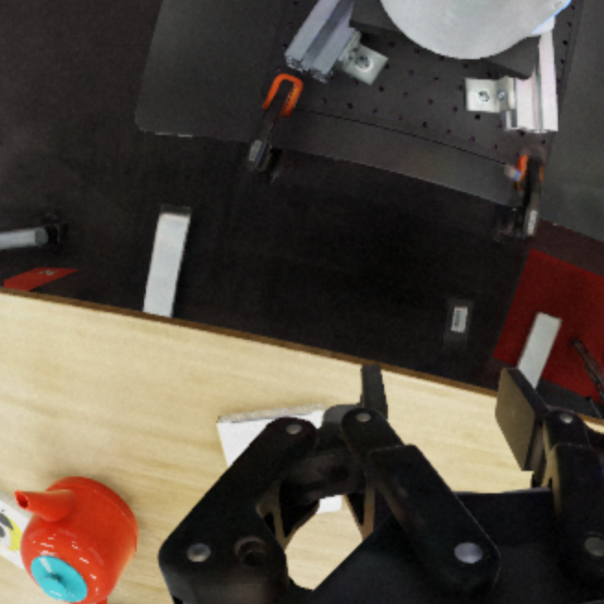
From the lens, the red teapot seen at column 80, row 536 is about 12.8 inches away.
Relative to the camera, the point at column 471, row 274 sits at a depth of 48.6 inches.
Between the point at column 139, row 19 and the point at column 253, row 342, the greater distance from the camera belongs to the point at column 139, row 19.
